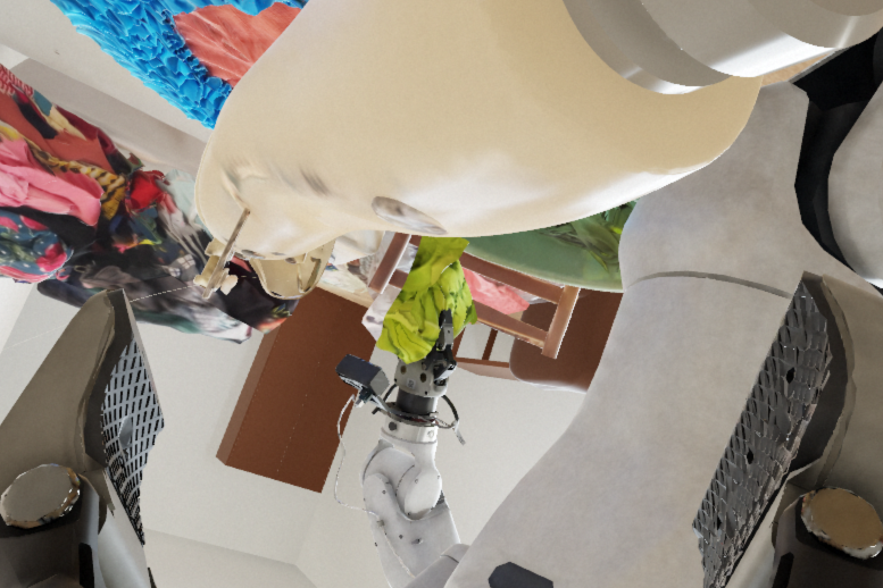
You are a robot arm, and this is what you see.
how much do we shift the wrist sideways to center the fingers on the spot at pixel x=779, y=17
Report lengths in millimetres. About 62mm right.
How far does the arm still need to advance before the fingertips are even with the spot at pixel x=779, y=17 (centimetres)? Estimated 4.8cm.
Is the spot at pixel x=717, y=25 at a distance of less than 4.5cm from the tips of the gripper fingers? Nope
